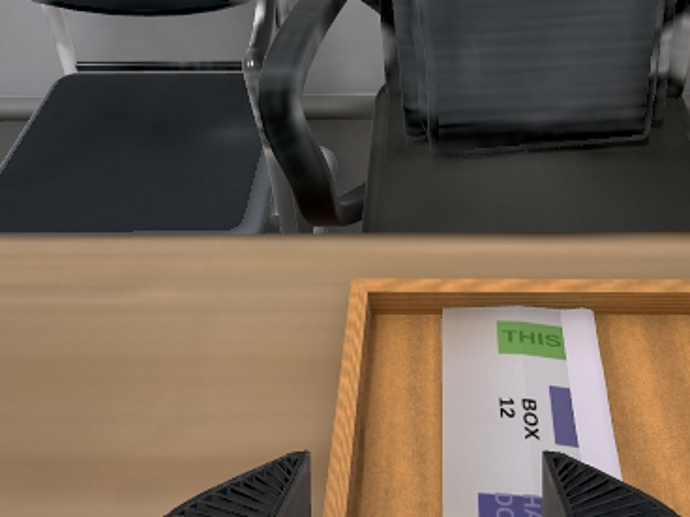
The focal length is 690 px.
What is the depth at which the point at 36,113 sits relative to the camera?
1.233 metres

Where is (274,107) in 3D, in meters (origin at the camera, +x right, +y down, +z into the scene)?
(-0.071, -0.157, 0.740)

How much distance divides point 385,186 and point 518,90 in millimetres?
212

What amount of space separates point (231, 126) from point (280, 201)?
0.195m

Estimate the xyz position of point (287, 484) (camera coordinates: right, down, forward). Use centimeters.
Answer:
(-1.3, 5.3, 16.3)

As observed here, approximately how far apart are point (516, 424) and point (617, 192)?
0.666 metres

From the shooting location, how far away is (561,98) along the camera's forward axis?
34.44 inches

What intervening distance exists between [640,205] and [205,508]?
80.1 centimetres

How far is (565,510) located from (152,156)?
1.062 m

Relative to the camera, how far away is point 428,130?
92.9 centimetres

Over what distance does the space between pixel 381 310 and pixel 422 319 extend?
0.066 feet

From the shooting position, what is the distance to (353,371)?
0.289 metres

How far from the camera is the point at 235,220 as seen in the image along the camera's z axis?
100.9cm

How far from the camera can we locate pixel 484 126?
35.35 inches

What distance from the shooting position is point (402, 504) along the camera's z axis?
26.4 cm

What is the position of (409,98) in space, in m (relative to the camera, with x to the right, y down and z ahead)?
(0.087, -0.213, 0.918)

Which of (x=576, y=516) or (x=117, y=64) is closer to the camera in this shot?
(x=576, y=516)

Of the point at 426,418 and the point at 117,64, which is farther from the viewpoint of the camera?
the point at 117,64

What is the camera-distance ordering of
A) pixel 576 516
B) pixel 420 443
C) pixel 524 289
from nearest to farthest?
pixel 576 516 → pixel 420 443 → pixel 524 289

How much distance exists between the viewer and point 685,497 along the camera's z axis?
25.0cm

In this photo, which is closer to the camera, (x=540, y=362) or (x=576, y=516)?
(x=576, y=516)

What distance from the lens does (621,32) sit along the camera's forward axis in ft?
2.722

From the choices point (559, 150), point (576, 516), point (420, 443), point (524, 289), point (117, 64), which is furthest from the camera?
point (117, 64)
